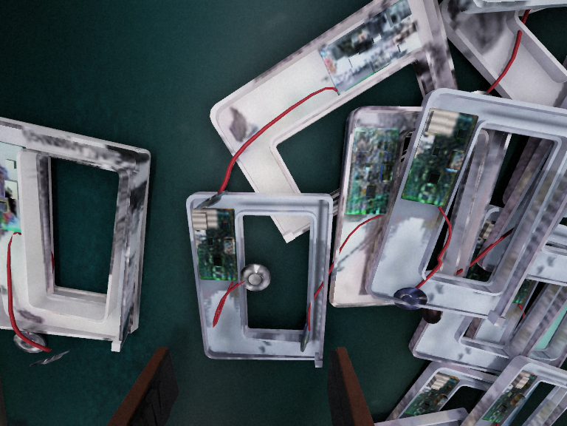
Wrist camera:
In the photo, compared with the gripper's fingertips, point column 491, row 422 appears lower.
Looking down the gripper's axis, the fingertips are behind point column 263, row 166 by 0.024 metres.
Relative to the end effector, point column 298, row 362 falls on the right.
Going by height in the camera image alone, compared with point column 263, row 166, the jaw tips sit lower.
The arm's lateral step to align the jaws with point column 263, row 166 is 0.006 metres right.
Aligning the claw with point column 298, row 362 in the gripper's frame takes 0.024 metres right and 0.025 metres down.
